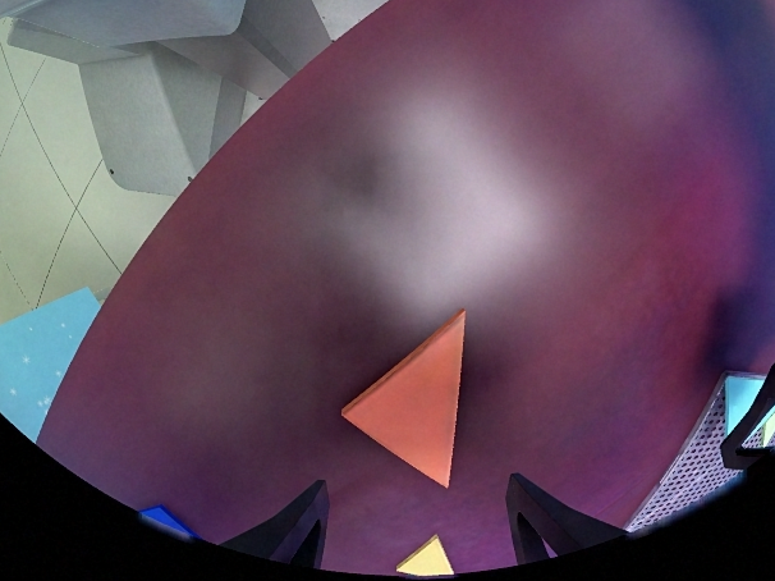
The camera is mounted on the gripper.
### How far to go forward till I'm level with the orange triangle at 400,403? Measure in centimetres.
approximately 3.5 cm

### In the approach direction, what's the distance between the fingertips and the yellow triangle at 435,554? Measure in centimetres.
approximately 4.2 cm

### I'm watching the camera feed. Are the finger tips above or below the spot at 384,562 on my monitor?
above

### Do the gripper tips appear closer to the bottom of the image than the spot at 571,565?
no

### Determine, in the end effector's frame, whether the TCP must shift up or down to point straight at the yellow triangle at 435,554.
down

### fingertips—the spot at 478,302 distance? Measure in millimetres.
approximately 75 mm

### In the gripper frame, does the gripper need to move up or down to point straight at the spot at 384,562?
down

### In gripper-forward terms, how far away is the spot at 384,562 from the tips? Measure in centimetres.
approximately 4.6 cm

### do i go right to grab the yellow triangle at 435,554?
yes

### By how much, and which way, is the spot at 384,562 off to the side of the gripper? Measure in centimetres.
1.8 cm to the left

